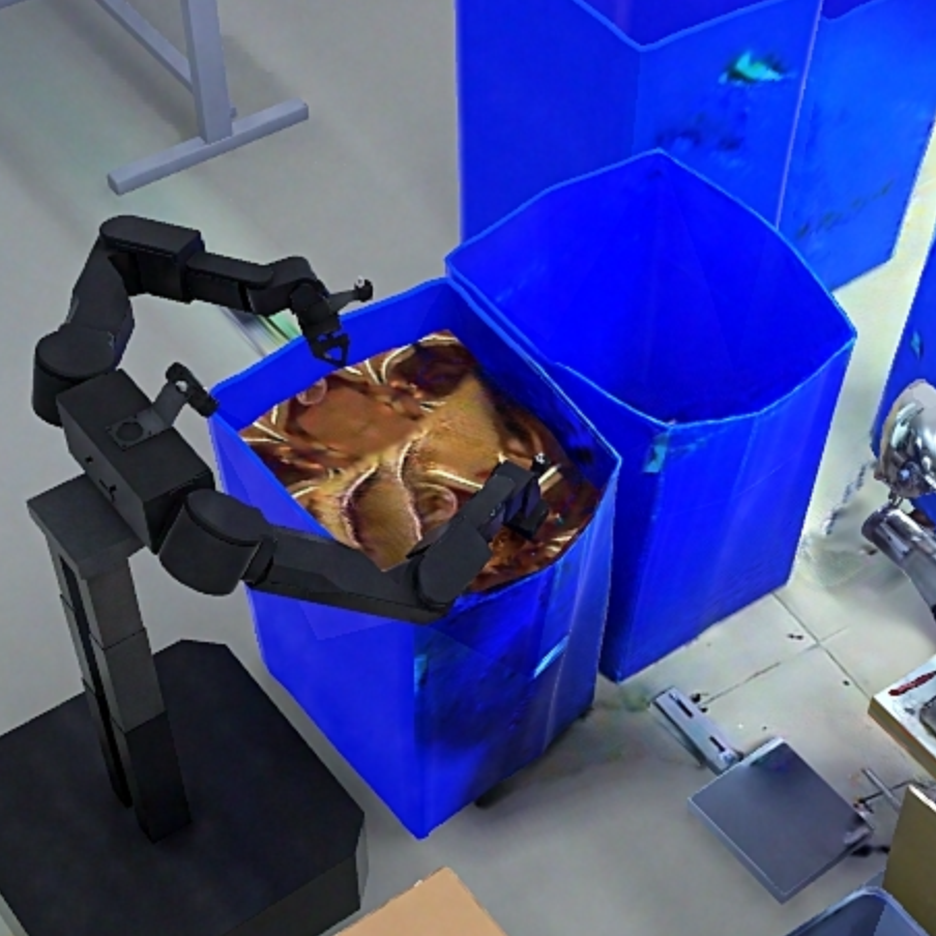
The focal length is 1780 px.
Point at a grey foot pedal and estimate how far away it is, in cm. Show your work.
Pixel: (783, 843)
Edges: (730, 768), (830, 868)
Span in pixels = √((830 − 730)² + (868 − 768)²) = 141 px
Actual span ≈ 29.2 cm
Distance = focal length × actual span ÷ span in pixels = 1780 × 29.2 ÷ 141 = 368.6 cm
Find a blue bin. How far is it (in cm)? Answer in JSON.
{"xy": [402, 711], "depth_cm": 318.1}
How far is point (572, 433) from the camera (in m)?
3.27
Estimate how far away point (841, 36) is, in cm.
389.3
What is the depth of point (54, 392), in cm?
267.2
